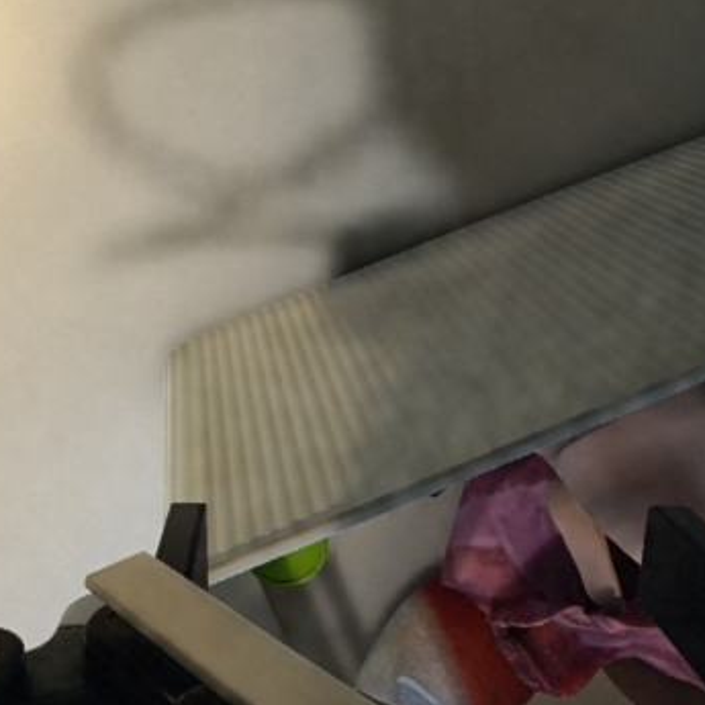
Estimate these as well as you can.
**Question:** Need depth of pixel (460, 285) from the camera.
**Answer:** About 33.2 cm

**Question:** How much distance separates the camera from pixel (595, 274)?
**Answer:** About 30.7 cm

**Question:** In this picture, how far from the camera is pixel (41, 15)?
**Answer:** About 30.7 cm

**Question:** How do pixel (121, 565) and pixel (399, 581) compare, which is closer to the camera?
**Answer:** Pixel (121, 565)

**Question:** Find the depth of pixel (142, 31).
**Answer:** About 31.8 cm

